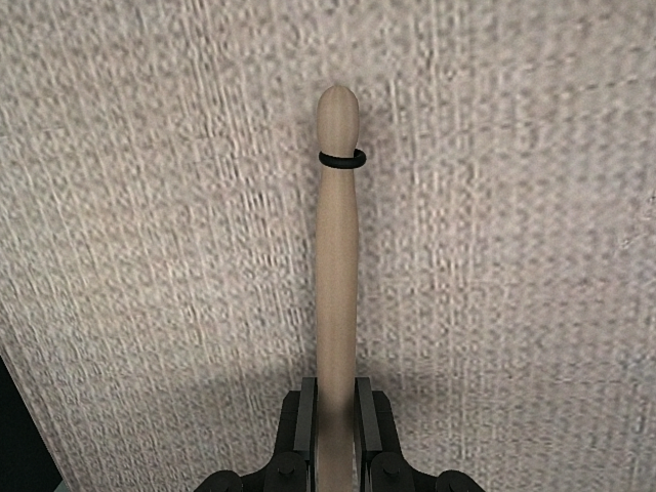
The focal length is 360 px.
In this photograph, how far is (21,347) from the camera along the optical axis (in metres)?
0.169

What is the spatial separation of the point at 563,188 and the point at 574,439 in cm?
13.6

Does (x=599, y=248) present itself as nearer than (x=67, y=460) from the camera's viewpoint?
Yes

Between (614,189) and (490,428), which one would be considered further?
(490,428)

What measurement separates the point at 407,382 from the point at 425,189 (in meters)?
0.095

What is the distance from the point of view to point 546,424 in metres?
0.185

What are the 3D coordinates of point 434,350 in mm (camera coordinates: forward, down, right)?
(170, 49, 50)

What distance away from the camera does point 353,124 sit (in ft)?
0.347

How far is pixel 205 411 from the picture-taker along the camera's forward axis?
0.181 metres

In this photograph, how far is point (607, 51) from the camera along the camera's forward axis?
0.129 metres

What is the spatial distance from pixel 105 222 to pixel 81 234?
0.012 meters

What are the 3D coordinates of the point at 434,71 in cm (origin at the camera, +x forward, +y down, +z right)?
(13.1, -6.4, 3.9)

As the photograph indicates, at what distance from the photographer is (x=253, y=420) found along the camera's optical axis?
0.183 m

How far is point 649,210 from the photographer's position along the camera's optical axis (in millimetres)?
148

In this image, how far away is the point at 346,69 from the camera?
0.130 meters

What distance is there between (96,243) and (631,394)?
0.262 m

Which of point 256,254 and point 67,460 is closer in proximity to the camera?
point 256,254
